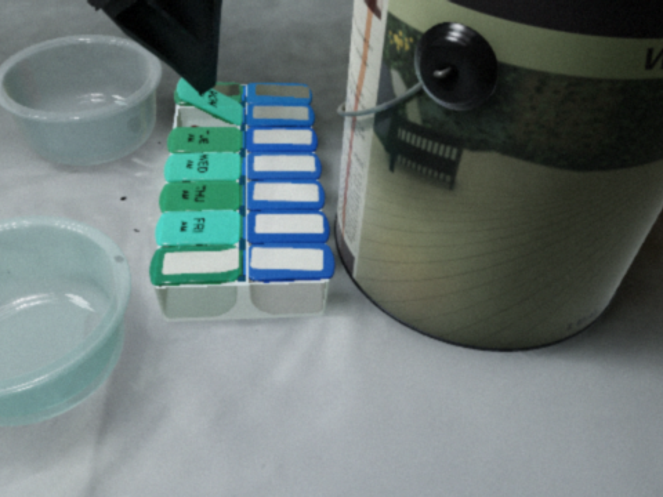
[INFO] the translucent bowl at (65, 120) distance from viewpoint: 14.8 inches.
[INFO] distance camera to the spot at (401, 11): 9.5 inches.
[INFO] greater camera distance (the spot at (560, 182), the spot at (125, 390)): The spot at (125, 390).
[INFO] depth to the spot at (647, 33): 8.3 inches.
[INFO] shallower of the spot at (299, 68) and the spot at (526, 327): The spot at (526, 327).
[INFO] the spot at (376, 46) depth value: 10.4 inches.
